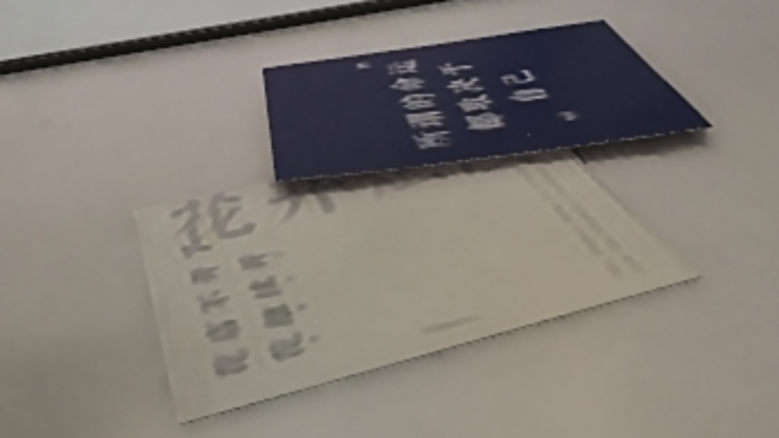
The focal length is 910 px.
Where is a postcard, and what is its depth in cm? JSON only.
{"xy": [587, 66], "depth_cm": 34.1}
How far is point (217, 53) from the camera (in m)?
0.394
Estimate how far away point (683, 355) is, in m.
0.221
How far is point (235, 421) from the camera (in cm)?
21.8
